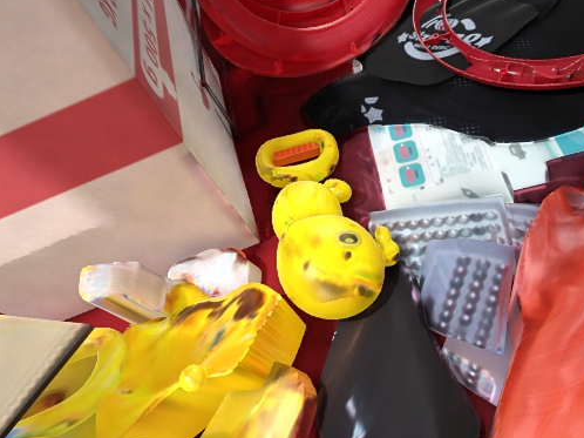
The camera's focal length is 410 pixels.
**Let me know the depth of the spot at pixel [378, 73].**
In camera coordinates, the spot at pixel [378, 73] has a depth of 50.4 cm.

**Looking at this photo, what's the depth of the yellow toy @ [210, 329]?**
Along the camera's viewing axis, the yellow toy @ [210, 329] is 34.0 cm out.

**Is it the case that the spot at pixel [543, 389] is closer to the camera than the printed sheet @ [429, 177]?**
Yes.

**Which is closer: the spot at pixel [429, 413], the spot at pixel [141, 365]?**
For the spot at pixel [429, 413] versus the spot at pixel [141, 365], closer to the camera is the spot at pixel [429, 413].

